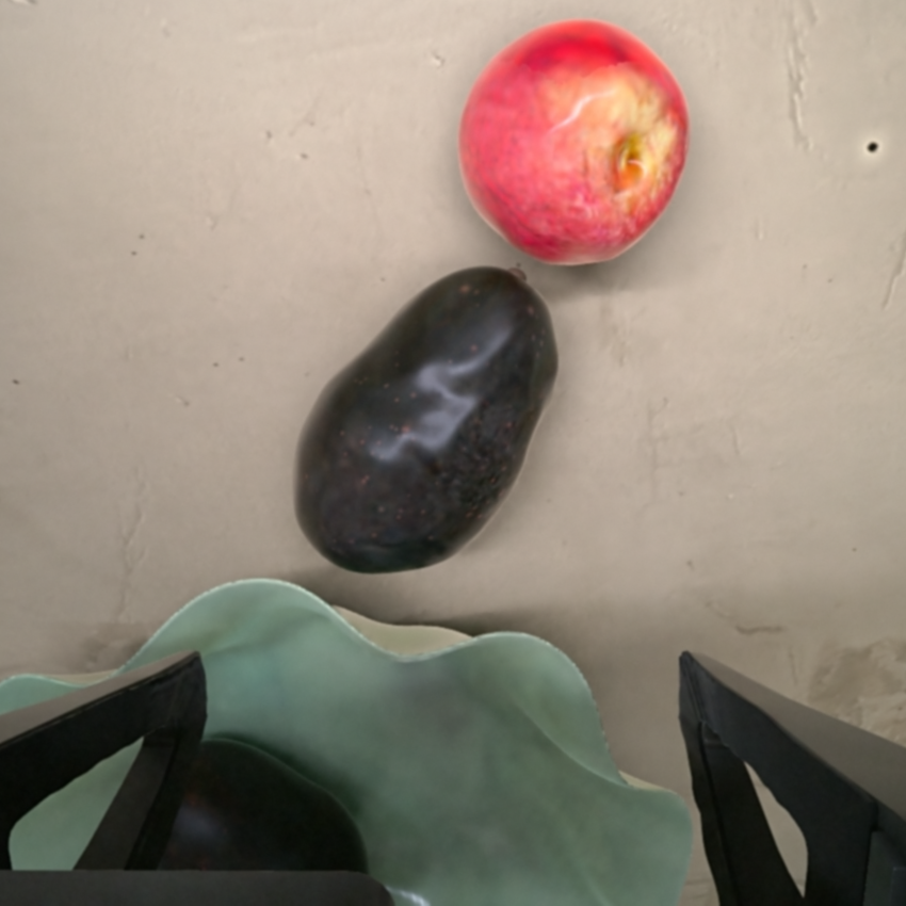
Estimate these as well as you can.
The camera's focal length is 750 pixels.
Robot, how far are your fingertips from the black avocado seen at 440,456?
Distance is 5.3 cm.
I need to point straight at the red apple seen at 548,99. How much left/right, how much up/down?
2.1 cm right and 11.1 cm up, then it's aligned.
Tell me how much farther the gripper must advance to line up with the red apple seen at 548,99.
3.9 cm ahead.
Work out how much the end effector should move sideways and vertically to point at the point at 512,194.
1.4 cm right and 9.1 cm up to line up with the point at 512,194.
Is the point at 822,512 leftward or rightward of the gripper?
Easy: right.
How much does the wrist need to advance for the fingertips to be even with the point at 822,512?
Roughly 11.7 cm ahead of the tips.
Align with the point at 321,7: left or right?
Going by the photo, left.
How far must I push the gripper forward so the fingertips line up with the point at 512,194?
Something like 4.4 cm.
